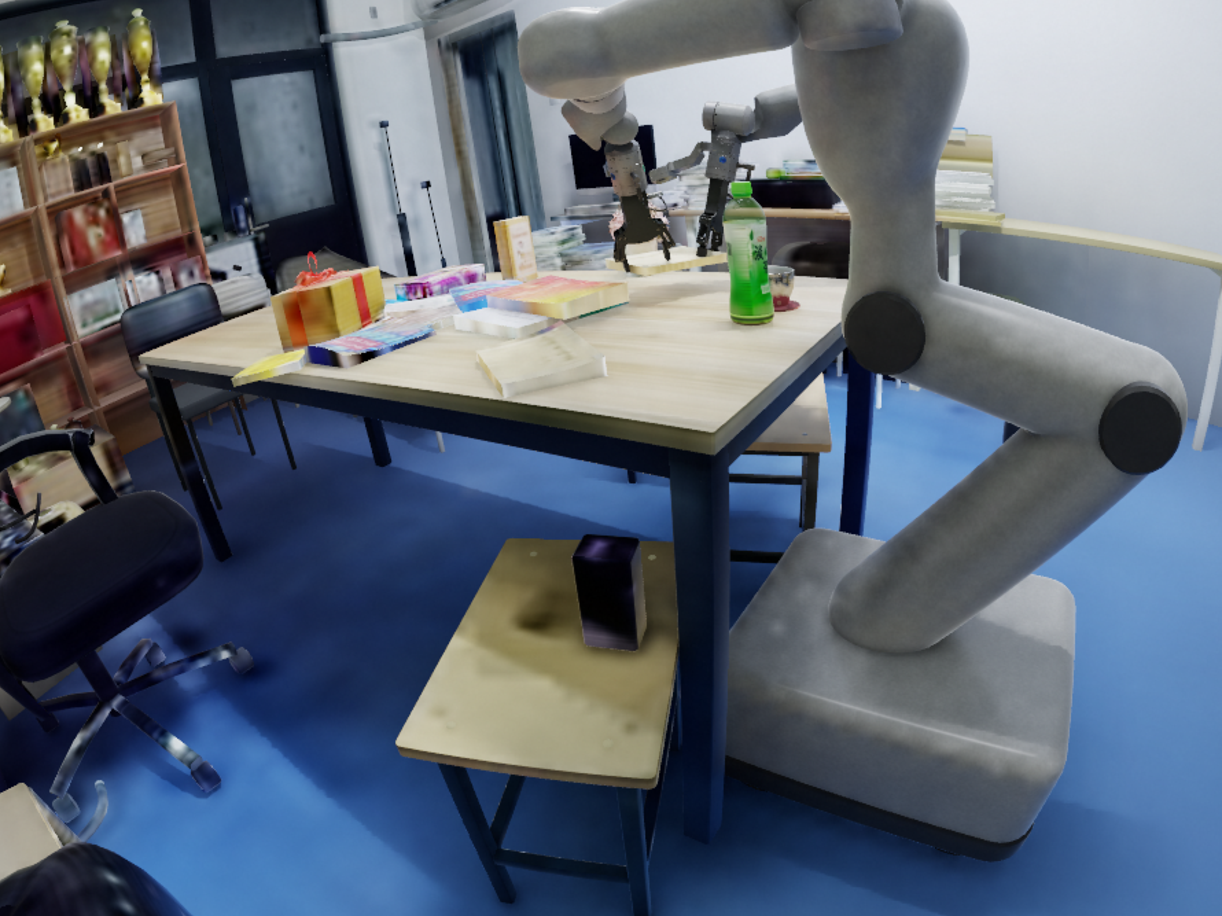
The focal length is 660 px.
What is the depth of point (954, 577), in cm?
78.2
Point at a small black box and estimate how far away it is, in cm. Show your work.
Location: (602, 618)
Opposite edges: (576, 595), (643, 589)
Size in pixels = sqrt((643 - 576)**2 + (595 - 589)**2) = 67 px
Physical size ~ 7.9 cm
Distance from the camera = focal length * physical size / size in pixels = 660 * 7.9 / 67 = 77.8 cm
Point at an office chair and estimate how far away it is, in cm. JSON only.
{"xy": [148, 565], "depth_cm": 105.1}
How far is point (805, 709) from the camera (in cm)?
84.5
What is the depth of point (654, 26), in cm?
53.1
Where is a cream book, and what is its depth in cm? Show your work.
Location: (547, 364)
Opposite edges: (483, 369), (593, 346)
Size in pixels = sqrt((593 - 483)**2 + (369 - 346)**2) = 112 px
Physical size ~ 14.8 cm
Distance from the camera = focal length * physical size / size in pixels = 660 * 14.8 / 112 = 87.2 cm
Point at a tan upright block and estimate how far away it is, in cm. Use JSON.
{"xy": [516, 260], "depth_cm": 148.0}
